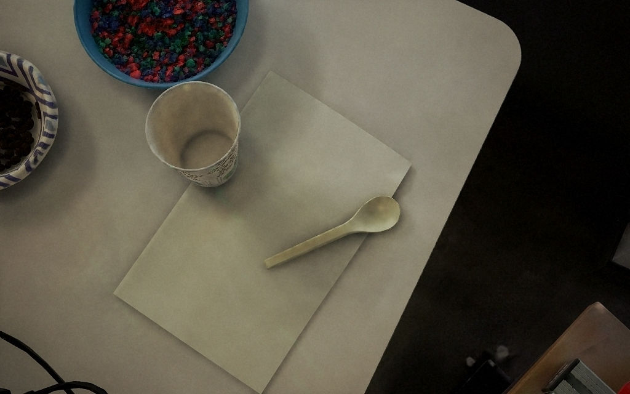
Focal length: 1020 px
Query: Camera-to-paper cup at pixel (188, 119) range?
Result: 40.0 in
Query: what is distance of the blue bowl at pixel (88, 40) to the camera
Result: 40.3 in
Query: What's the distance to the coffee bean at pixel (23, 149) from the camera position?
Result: 41.3 in
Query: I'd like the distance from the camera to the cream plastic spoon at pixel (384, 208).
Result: 40.9 in
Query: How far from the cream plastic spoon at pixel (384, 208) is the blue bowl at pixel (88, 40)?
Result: 13.5 in
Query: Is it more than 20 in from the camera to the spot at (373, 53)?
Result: yes
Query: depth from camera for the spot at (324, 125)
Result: 41.7 in
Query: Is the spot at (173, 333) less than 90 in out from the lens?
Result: yes
